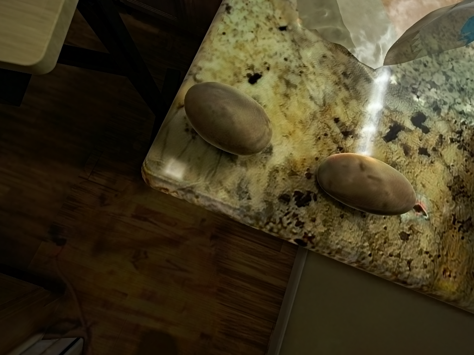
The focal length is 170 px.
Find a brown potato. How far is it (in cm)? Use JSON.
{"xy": [239, 131], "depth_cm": 13.3}
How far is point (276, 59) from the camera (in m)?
0.198
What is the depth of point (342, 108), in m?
0.197
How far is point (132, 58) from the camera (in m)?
0.400
